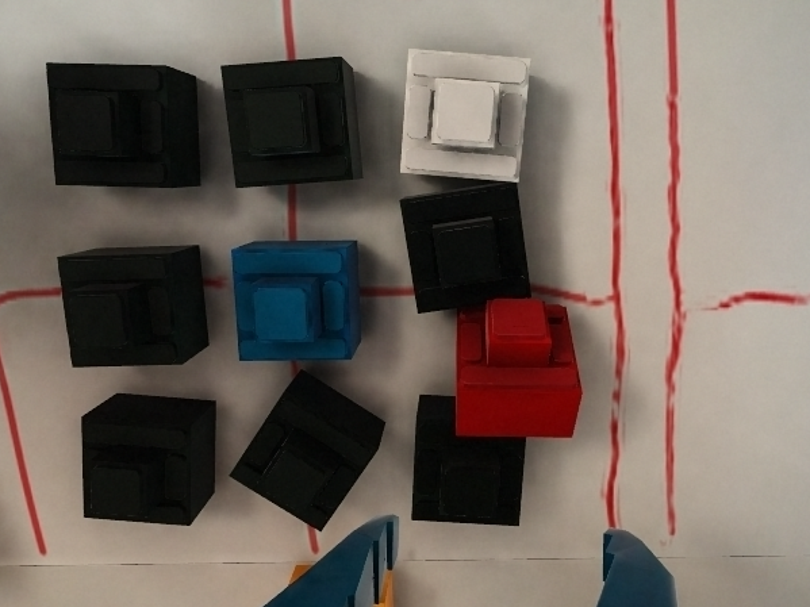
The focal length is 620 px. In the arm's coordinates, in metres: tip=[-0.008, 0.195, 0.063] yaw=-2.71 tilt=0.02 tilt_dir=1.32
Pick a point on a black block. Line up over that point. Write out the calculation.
Black block: pixel (161, 463)
Where the gripper would land: (456, 470)
Offset right in the image ~ -0.085 m
Offset up in the image ~ -0.004 m
Image right, in the arm's axes = (cos(yaw), sin(yaw)) = (cos(-2.71), sin(-2.71)) = (-0.908, -0.418)
Image up, in the arm's axes = (-sin(yaw), cos(yaw)) = (0.418, -0.908)
Move = offset right * image right + offset up * image up = -0.085 * (-0.908, -0.418) + (-0.004) * (0.418, -0.908) = (0.076, 0.039) m
New position = tip + move = (-0.008, 0.195) + (0.076, 0.039) = (0.068, 0.234) m
Distance to move = sqrt(0.076**2 + 0.039**2) = 0.085 m
Already lined up (within 0.02 m)? 0.085 >= 0.02, so no
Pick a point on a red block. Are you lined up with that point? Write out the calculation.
Red block: pixel (541, 390)
Where the gripper would land: (456, 470)
Offset right in the image ~ 0.021 m
Offset up in the image ~ 0.024 m
Image right, in the arm's axes = (cos(yaw), sin(yaw)) = (cos(-2.71), sin(-2.71)) = (-0.908, -0.418)
Image up, in the arm's axes = (-sin(yaw), cos(yaw)) = (0.418, -0.908)
Move = offset right * image right + offset up * image up = 0.021 * (-0.908, -0.418) + 0.024 * (0.418, -0.908) = (-0.009, -0.031) m
New position = tip + move = (-0.008, 0.195) + (-0.009, -0.031) = (-0.017, 0.164) m
Distance to move = sqrt((-0.009)**2 + (-0.031)**2) = 0.032 m
Lined up (within 0.02 m)? 0.032 >= 0.02, so no
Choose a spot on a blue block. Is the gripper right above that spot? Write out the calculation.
Blue block: pixel (317, 306)
Where the gripper would land: (456, 470)
Offset right in the image ~ -0.038 m
Offset up in the image ~ 0.044 m
Image right, in the arm's axes = (cos(yaw), sin(yaw)) = (cos(-2.71), sin(-2.71)) = (-0.908, -0.418)
Image up, in the arm's axes = (-sin(yaw), cos(yaw)) = (0.418, -0.908)
Move = offset right * image right + offset up * image up = -0.038 * (-0.908, -0.418) + 0.044 * (0.418, -0.908) = (0.053, -0.024) m
New position = tip + move = (-0.008, 0.195) + (0.053, -0.024) = (0.045, 0.171) m
Distance to move = sqrt(0.053**2 + (-0.024)**2) = 0.058 m
Lined up (within 0.02 m)? 0.058 >= 0.02, so no
